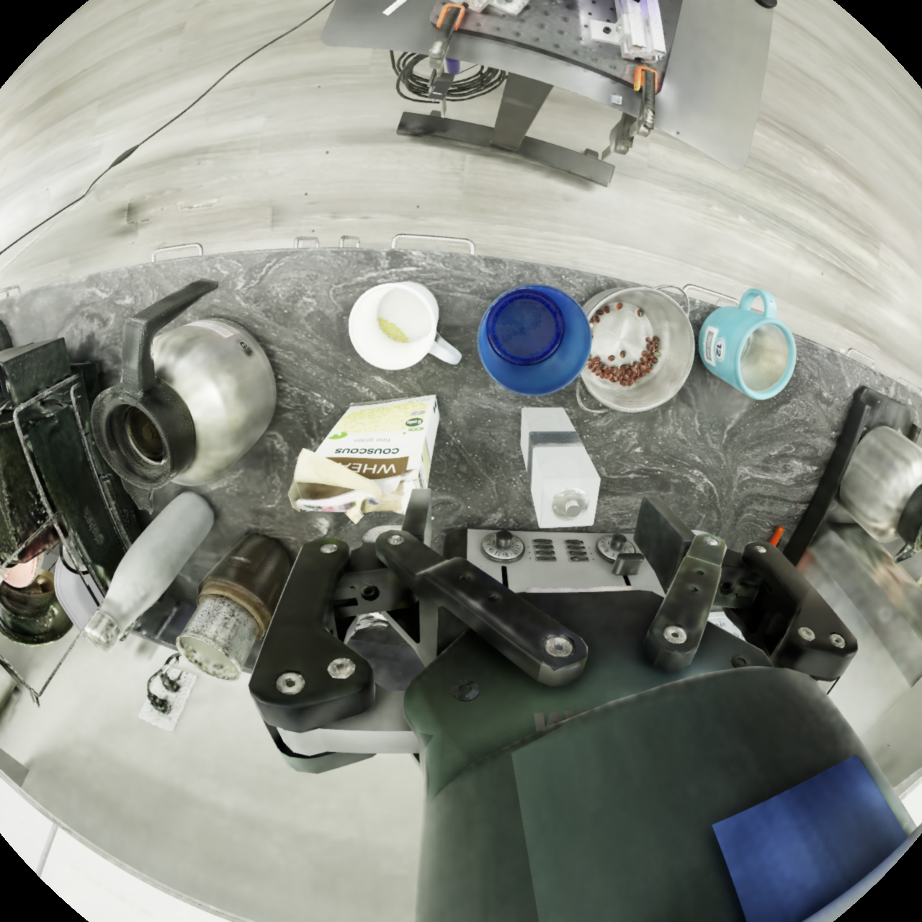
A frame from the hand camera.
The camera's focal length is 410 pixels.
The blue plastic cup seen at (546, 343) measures 8.5 centimetres across.
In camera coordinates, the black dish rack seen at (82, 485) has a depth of 38.8 centimetres.
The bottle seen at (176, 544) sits 42.2 centimetres from the camera.
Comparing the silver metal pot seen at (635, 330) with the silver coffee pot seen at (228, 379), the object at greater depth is the silver metal pot.
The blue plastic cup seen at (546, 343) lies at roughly 33.8 centimetres from the camera.
